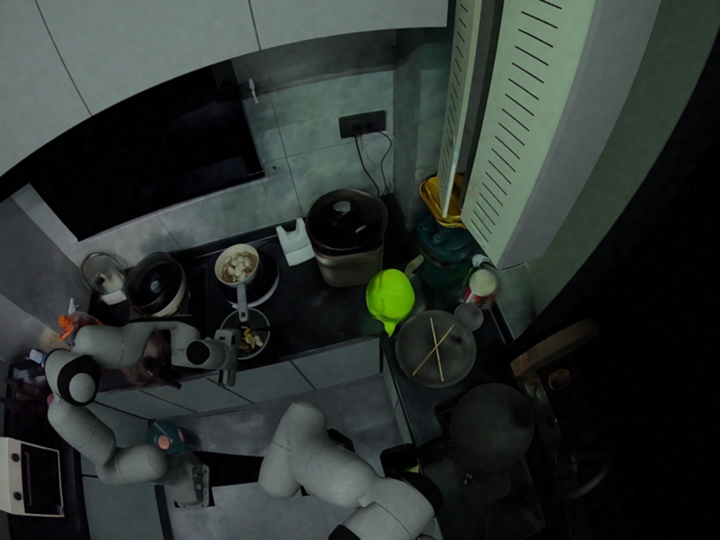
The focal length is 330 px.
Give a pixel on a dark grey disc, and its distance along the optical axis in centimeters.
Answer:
(477, 418), 102.5 centimeters

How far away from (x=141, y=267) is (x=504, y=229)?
4.648ft

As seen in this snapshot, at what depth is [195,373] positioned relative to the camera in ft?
2.88

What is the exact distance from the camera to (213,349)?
0.85m

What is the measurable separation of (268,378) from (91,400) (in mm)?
942

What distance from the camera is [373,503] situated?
43.9 cm

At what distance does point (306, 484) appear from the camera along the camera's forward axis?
50.6cm

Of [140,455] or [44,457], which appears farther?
[44,457]

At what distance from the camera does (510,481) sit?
3.362ft

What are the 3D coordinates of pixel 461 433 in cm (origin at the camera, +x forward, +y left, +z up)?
(98.3, -34.4, -55.4)

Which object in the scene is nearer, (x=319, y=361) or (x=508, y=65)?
(x=508, y=65)

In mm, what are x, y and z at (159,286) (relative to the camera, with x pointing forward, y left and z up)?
(1204, 843, -69)

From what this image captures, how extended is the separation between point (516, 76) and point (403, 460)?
4.479 feet

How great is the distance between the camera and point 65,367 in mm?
477

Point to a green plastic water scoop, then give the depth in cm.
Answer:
(385, 296), 127.6 cm

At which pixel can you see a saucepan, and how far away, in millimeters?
(257, 265), 1214 millimeters

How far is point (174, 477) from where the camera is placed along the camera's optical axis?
2.529 ft

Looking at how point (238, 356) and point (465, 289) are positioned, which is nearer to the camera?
point (238, 356)

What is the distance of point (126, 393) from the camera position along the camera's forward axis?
3.979 feet

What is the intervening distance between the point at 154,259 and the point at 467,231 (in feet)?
4.28
